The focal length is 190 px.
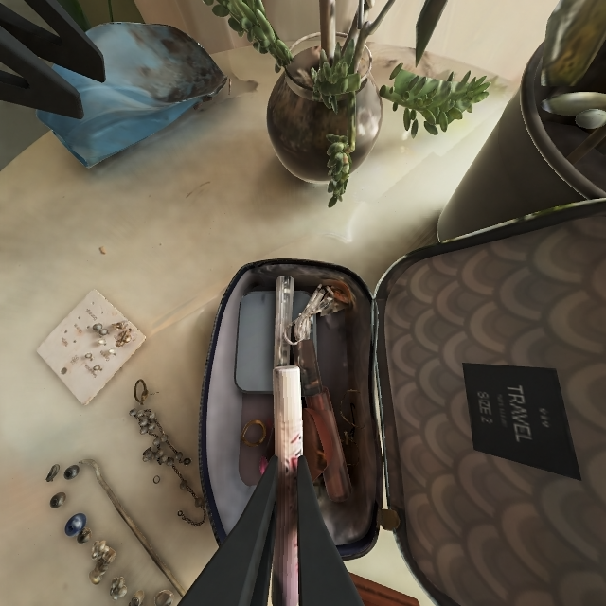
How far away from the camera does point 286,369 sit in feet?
0.312

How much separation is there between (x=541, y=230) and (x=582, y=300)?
38 mm

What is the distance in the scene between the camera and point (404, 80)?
0.165 metres

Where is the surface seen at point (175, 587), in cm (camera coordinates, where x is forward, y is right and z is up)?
(14.9, -9.9, -22.0)

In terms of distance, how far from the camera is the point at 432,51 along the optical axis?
272mm

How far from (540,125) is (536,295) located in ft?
0.269

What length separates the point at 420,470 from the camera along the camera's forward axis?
0.113 meters

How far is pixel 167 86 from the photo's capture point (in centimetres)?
23.9

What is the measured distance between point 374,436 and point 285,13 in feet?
1.672

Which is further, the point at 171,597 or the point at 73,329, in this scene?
the point at 73,329

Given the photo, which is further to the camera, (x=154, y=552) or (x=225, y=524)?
(x=154, y=552)

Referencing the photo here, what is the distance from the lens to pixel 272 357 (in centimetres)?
17.0

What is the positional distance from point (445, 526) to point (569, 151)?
0.865 ft

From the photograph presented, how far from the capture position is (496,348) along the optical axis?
3.97 inches

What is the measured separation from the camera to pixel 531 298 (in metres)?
0.096

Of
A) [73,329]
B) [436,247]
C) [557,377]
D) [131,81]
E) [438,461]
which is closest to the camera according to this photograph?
[557,377]

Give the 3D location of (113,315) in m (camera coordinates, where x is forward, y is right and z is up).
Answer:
(0.192, -0.190, -0.013)
